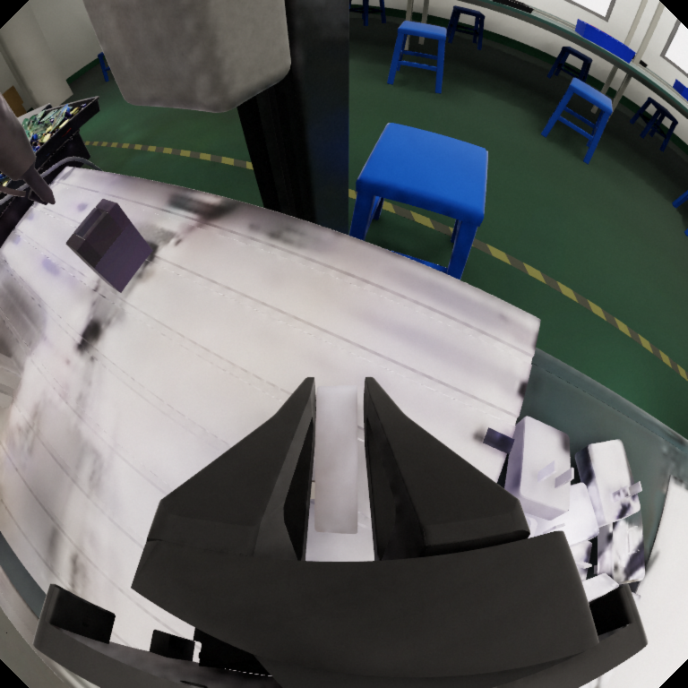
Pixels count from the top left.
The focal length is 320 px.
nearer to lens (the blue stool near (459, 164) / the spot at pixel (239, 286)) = the spot at pixel (239, 286)
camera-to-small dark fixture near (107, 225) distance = 0.14 m
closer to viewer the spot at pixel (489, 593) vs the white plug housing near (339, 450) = the spot at pixel (489, 593)
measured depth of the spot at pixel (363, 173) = 0.67 m
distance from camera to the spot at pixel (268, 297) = 0.17 m
